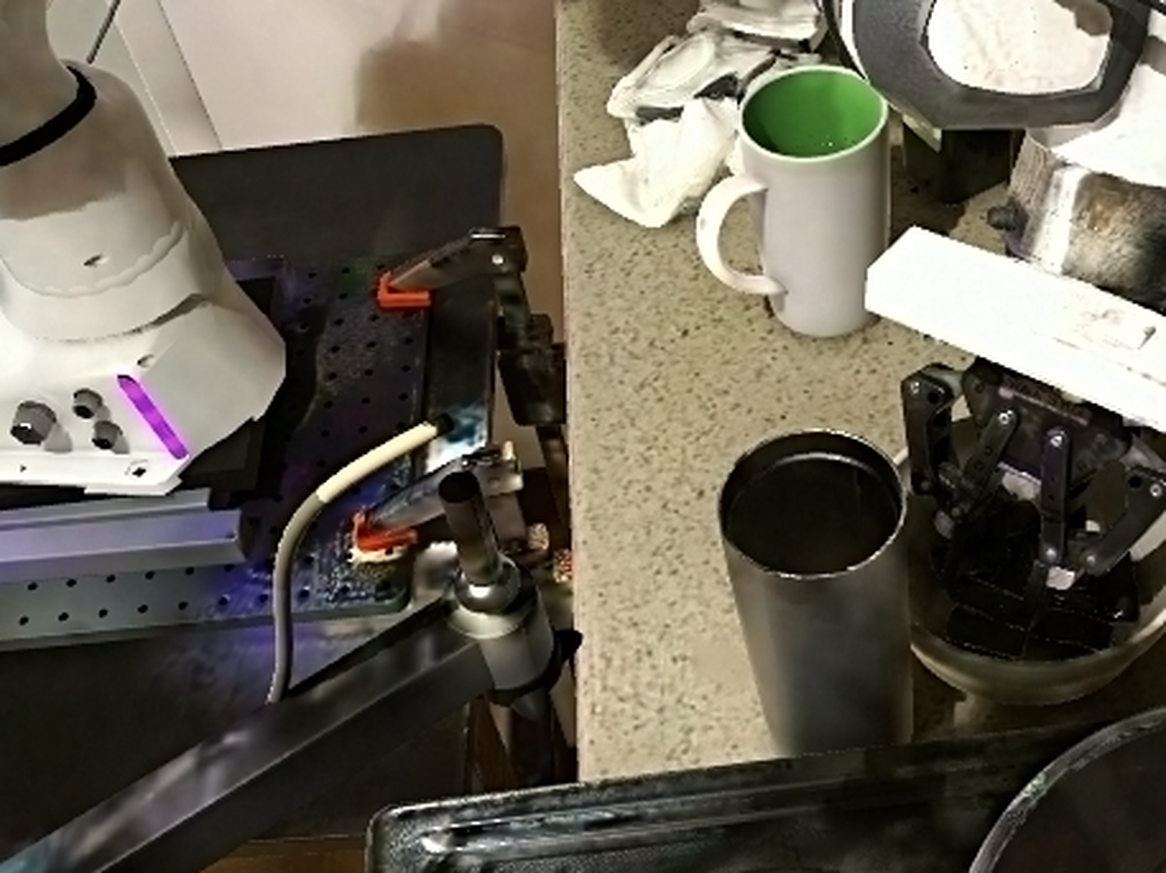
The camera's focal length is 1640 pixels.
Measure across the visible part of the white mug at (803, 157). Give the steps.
Actual size ≈ 15.8 cm
Opposite edges: (778, 319), (819, 63)
Size in the image = sqrt((819 - 778)^2 + (319 - 63)^2) = 259 px
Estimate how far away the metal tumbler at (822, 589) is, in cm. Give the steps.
Actual size ≈ 7.5 cm
Opposite edges: (735, 600), (908, 580)
Size in the image = sqrt((908 - 735)^2 + (600 - 580)^2) = 174 px
Distance = focal length * actual size / size in the image = 1640 * 7.5 / 174 = 70.7 cm
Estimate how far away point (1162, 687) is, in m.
0.825
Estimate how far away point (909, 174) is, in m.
1.093
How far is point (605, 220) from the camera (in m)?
1.108
